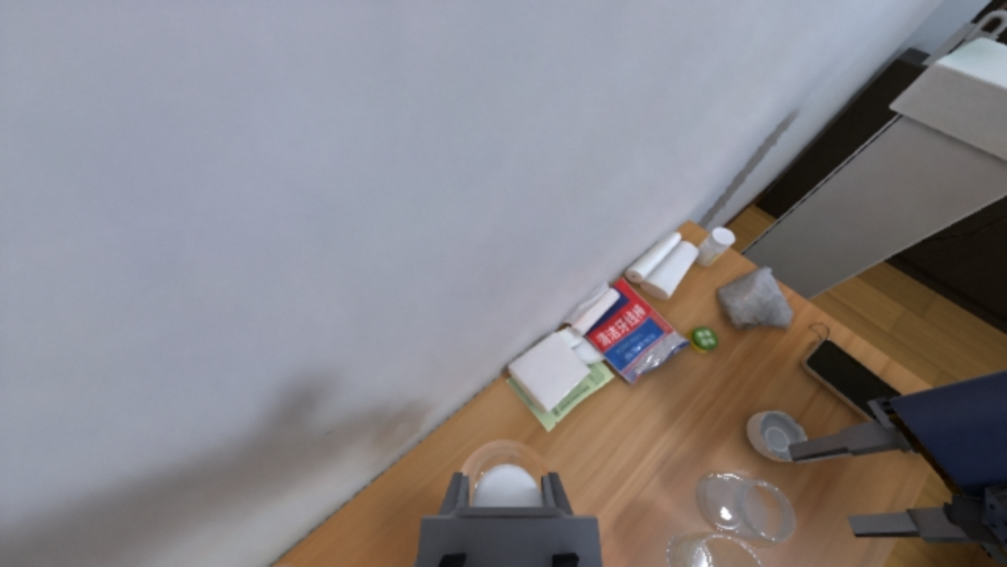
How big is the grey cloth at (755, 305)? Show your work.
Actual size ≈ 9.2 cm
Opposite edges: (741, 277), (765, 325)
Apparent size = sqrt((765 - 741)^2 + (325 - 277)^2) = 54 px
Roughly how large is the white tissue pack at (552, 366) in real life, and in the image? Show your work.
Actual size ≈ 9.6 cm
Opposite edges: (524, 392), (572, 350)
Apparent size = sqrt((572 - 524)^2 + (392 - 350)^2) = 64 px
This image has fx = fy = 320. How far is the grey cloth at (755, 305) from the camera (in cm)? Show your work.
Depth = focal length * actual size / apparent size = 320 * 9.2 / 54 = 54.5 cm
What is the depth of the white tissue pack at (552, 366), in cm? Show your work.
Depth = focal length * actual size / apparent size = 320 * 9.6 / 64 = 48.0 cm
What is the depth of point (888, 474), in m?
0.439
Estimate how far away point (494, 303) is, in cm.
29.2
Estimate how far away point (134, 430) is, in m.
0.130
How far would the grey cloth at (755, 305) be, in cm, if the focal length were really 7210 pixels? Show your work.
Depth = focal length * actual size / apparent size = 7210 * 9.2 / 54 = 1228.4 cm
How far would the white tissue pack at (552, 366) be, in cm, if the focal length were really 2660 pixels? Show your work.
Depth = focal length * actual size / apparent size = 2660 * 9.6 / 64 = 399.0 cm
